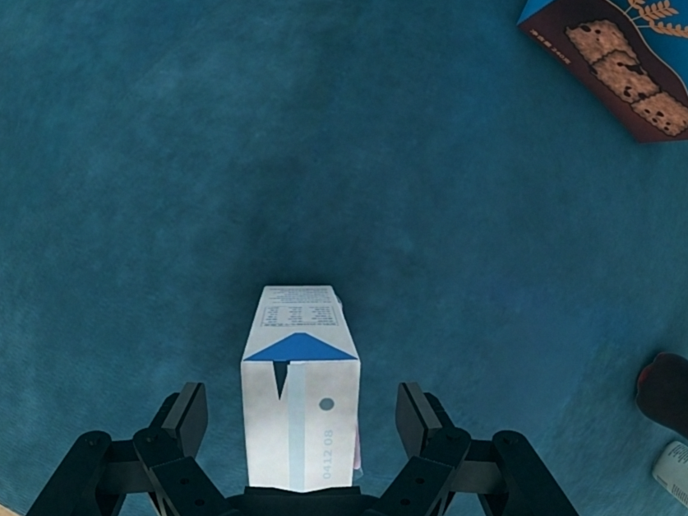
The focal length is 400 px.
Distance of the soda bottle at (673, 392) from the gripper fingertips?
around 12.1 in
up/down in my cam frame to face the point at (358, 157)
up
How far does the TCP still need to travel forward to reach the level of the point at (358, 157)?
around 3.2 in
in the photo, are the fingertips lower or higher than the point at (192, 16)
lower
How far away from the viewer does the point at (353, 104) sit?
around 8.6 in
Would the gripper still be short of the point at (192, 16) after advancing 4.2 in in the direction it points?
no
